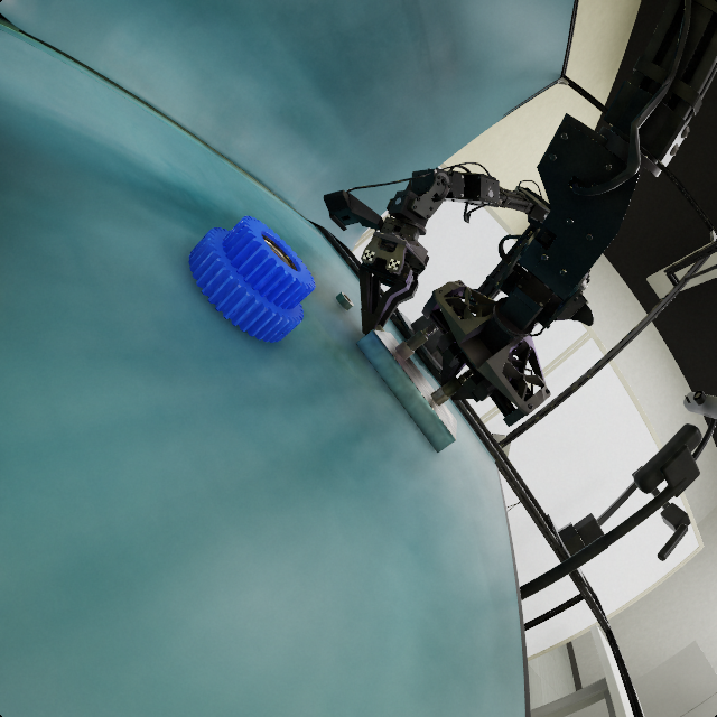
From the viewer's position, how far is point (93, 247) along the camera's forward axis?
0.12 meters

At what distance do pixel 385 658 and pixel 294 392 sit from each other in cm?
14.2

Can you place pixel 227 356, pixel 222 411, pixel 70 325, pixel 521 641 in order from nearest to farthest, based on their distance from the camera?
pixel 70 325 → pixel 222 411 → pixel 227 356 → pixel 521 641

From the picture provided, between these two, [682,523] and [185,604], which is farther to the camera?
[682,523]

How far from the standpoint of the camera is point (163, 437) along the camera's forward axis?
9.7cm

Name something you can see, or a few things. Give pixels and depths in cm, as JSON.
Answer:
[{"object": "metal base plate", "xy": [389, 356], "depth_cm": 37.1}, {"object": "large blue gear", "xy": [231, 283], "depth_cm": 17.5}]

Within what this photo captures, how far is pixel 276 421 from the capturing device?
0.521 ft

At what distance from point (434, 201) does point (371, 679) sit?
0.45 meters

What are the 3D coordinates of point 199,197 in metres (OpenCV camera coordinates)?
(-0.145, -0.147, 0.272)

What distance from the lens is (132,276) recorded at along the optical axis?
0.430ft

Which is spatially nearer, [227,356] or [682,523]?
[227,356]

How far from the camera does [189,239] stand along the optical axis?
204mm

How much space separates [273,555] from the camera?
10.1 cm

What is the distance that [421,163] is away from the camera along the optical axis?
0.88 metres

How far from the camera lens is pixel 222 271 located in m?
0.17

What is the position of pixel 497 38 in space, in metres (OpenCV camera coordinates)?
(0.337, -0.772, 0.538)

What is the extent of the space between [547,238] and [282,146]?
56.2 centimetres

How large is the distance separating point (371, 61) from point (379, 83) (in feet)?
0.22
